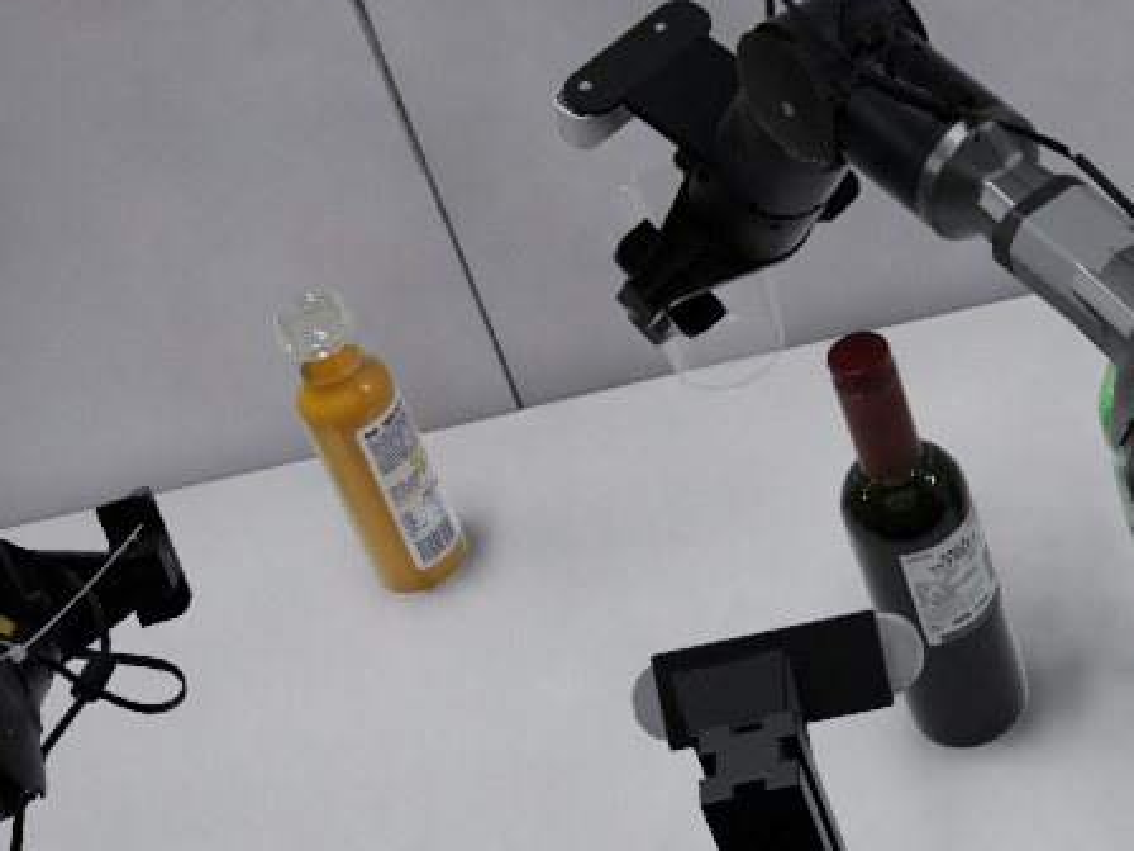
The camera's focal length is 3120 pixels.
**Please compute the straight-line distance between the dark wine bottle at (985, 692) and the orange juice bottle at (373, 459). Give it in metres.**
0.36 meters

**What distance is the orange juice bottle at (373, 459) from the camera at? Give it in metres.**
1.64 meters

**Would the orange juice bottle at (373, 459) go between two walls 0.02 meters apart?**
no

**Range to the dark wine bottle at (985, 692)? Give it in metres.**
1.50 meters

